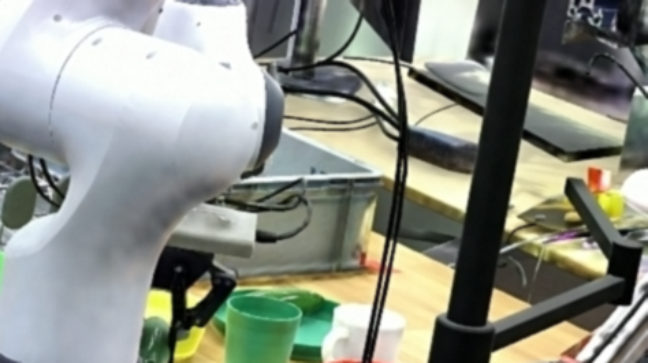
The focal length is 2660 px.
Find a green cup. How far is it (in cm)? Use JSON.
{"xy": [274, 322], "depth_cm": 257.9}
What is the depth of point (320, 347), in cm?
271.9
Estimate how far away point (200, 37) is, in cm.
226.6
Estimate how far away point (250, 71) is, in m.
2.242
